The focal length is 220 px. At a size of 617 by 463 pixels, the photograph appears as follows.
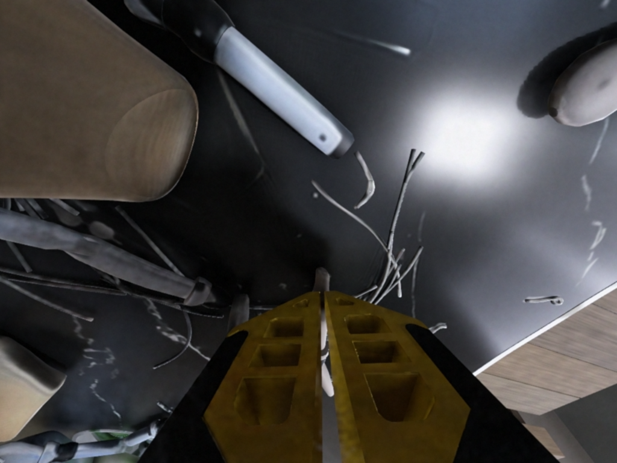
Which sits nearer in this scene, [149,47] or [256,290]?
[149,47]

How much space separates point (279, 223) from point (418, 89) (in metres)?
0.06

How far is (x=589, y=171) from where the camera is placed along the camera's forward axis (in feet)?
0.24

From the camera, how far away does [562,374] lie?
2.813 ft

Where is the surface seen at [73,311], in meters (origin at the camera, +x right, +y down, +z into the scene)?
(-0.111, 0.038, 0.105)

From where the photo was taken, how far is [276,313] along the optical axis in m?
0.07

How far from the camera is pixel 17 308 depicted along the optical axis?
106mm

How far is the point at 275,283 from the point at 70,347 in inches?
5.00

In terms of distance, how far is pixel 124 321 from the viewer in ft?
0.37

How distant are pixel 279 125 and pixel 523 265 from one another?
0.12 meters

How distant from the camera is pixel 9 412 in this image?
110 millimetres

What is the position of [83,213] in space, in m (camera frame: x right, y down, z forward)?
(-0.081, -0.007, 0.080)

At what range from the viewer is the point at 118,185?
4.4 centimetres

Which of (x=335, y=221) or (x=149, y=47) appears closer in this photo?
(x=149, y=47)

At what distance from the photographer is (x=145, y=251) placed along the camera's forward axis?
0.292 ft

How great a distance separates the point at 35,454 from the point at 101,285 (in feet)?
0.56

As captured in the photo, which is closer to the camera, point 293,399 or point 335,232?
point 293,399
